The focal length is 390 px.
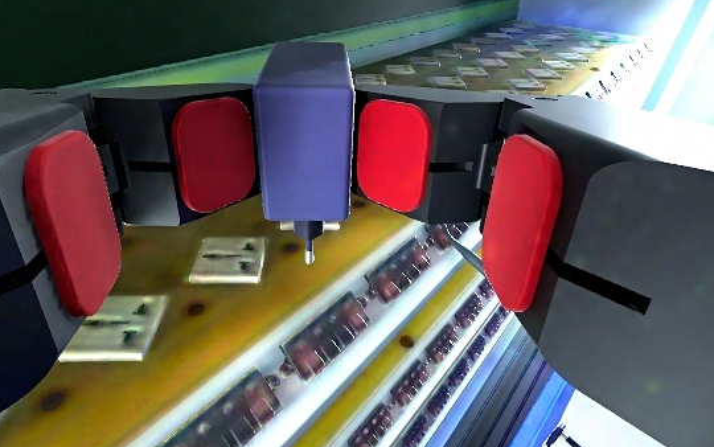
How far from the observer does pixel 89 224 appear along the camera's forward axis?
7.6cm

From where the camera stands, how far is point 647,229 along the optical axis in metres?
0.057

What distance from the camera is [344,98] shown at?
4.90 inches

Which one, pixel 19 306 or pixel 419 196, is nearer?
pixel 19 306

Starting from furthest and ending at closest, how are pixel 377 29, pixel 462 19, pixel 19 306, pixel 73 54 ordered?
pixel 462 19, pixel 377 29, pixel 73 54, pixel 19 306

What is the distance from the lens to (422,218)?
12.8 centimetres

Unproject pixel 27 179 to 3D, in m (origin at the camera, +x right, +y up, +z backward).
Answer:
(-0.052, 0.007, -0.059)

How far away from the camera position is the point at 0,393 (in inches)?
2.31

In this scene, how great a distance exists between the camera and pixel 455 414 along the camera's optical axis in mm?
767

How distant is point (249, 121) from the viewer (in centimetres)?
13.0

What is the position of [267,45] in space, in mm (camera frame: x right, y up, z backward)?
(-115, 226, -496)

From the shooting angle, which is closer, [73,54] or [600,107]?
[600,107]

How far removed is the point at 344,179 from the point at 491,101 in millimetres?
54

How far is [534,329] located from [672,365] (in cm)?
2.1

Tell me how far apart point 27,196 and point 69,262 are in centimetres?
1.3

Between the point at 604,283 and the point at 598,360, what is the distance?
0.013 m

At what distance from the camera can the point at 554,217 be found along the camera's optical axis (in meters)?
0.070
